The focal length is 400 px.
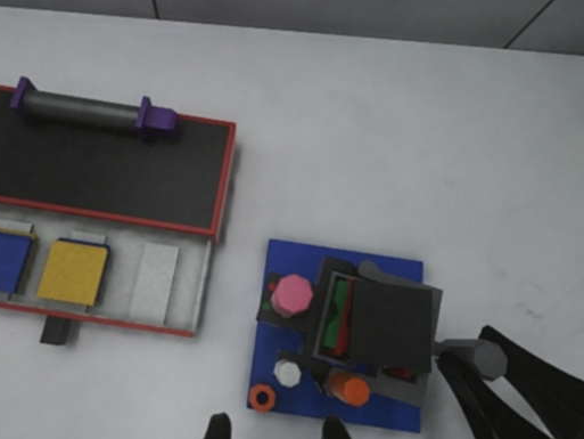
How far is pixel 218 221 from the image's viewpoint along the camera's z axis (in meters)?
0.339

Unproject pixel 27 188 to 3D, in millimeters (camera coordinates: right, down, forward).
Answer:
(-226, -26, 322)

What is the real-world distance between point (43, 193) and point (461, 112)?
42.9cm

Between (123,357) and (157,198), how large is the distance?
0.462 feet

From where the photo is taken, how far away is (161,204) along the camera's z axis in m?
0.335

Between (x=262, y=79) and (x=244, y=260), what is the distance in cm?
20.1

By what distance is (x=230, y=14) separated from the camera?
0.437m

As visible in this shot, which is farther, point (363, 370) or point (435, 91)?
point (435, 91)

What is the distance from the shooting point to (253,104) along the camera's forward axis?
0.424m

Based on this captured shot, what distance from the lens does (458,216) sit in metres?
0.419

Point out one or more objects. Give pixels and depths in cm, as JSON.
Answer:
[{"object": "yellow blue square tile", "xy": [83, 273], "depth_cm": 32.9}, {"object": "dark grey column", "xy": [394, 325], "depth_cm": 23.4}, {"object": "grey purple-ended rod", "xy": [80, 111], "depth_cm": 32.3}, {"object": "pin", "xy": [354, 397], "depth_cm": 21.4}]

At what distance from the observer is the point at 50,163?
331 millimetres

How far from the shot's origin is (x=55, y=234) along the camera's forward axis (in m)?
0.348

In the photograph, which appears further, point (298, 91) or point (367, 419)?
point (298, 91)

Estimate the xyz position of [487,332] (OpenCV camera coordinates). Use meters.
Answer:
(0.120, 0.070, 0.259)

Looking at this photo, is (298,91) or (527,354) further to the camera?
(298,91)

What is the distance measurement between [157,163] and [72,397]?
21.1 cm

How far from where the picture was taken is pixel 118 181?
0.335 meters
